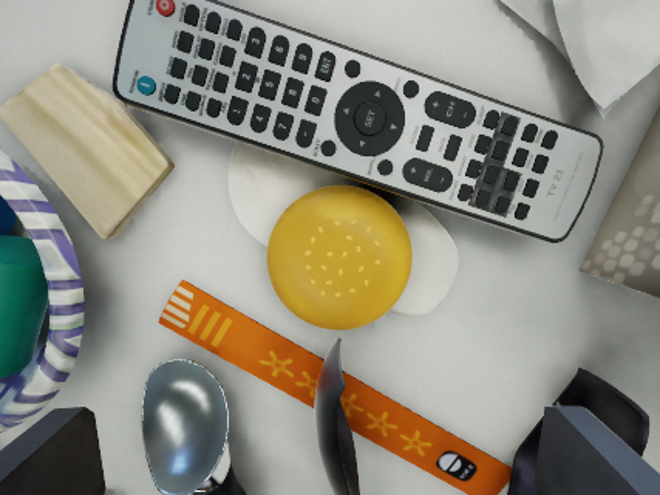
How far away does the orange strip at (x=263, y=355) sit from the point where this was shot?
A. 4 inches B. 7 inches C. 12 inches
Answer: B
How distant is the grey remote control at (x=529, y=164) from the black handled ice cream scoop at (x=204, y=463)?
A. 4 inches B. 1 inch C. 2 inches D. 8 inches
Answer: D
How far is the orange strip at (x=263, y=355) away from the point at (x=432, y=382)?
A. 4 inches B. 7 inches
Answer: A
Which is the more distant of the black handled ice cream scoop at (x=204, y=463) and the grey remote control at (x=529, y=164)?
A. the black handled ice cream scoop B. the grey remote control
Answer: A
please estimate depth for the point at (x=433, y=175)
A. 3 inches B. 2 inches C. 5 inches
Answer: C
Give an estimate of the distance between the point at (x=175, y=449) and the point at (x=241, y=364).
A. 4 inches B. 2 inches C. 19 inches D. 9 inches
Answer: B
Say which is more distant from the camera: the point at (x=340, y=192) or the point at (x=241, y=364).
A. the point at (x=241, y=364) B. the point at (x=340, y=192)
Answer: A
